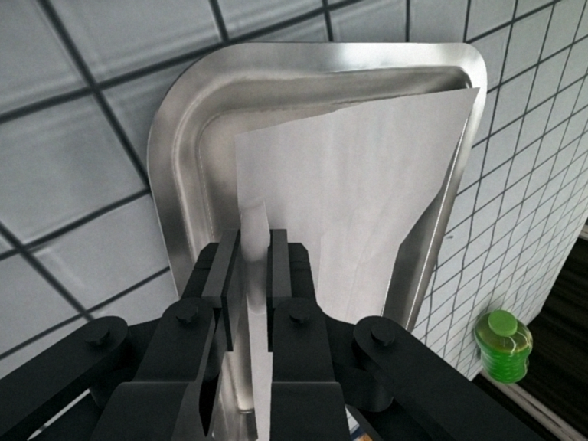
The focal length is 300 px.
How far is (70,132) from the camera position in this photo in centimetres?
9.5

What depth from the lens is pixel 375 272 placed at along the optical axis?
0.743 ft

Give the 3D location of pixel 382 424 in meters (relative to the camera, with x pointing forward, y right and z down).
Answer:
(0.070, 0.020, 0.046)

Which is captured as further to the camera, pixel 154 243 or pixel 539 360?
pixel 539 360

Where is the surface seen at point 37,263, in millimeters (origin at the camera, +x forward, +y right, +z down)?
(105, -94, 16)

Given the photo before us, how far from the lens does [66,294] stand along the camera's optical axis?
0.379ft

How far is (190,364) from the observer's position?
5.9 centimetres

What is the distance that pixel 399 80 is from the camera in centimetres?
14.6

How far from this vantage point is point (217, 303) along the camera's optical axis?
79mm

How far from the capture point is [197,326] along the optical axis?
0.221ft

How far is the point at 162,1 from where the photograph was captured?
9.4 centimetres

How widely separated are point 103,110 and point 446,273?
12.68 inches

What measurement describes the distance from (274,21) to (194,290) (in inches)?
4.06

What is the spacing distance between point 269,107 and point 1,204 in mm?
101

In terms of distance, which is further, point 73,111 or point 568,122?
point 568,122

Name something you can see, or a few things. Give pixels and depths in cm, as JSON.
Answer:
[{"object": "green drink bottle", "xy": [504, 352], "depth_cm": 42.3}]

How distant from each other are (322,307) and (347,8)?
143 millimetres

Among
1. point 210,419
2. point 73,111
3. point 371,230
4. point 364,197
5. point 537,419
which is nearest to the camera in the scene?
point 210,419
